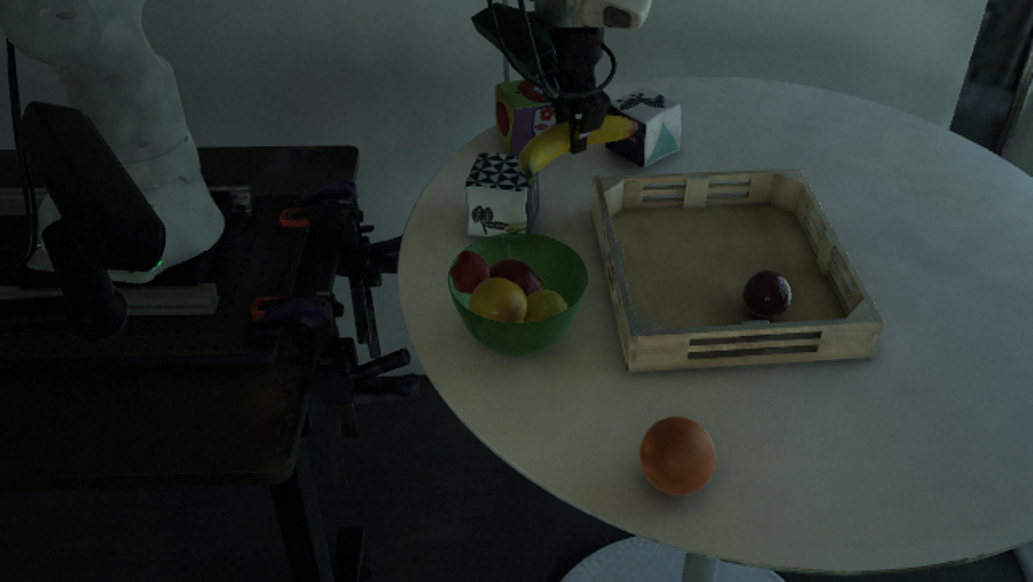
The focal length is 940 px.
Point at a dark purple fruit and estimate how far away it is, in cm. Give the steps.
Position in the image: (763, 293)
Opposite edges: (742, 293), (790, 293)
Apparent span = 790 - 742 = 48 px
Actual span ~ 5.4 cm
Distance = focal length * actual span / apparent span = 940 * 5.4 / 48 = 105.8 cm
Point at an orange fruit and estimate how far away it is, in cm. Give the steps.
Position in the image: (662, 459)
Opposite edges: (677, 416), (677, 494)
Apparent span = 494 - 416 = 78 px
Actual span ~ 7.0 cm
Distance = focal length * actual span / apparent span = 940 * 7.0 / 78 = 84.4 cm
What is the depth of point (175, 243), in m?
1.096
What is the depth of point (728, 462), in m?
0.935
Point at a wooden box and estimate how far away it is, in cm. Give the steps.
Position in the image: (706, 245)
Opposite edges: (606, 274), (849, 259)
Apparent span = sqrt((849 - 606)**2 + (274 - 259)**2) = 243 px
Actual span ~ 28.8 cm
Distance = focal length * actual span / apparent span = 940 * 28.8 / 243 = 111.4 cm
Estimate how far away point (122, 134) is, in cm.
100.9
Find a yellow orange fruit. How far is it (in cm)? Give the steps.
Position in the image: (495, 299)
Opposite edges: (469, 300), (526, 300)
Apparent span = 526 - 469 = 57 px
Actual span ~ 6.0 cm
Distance = focal length * actual span / apparent span = 940 * 6.0 / 57 = 98.9 cm
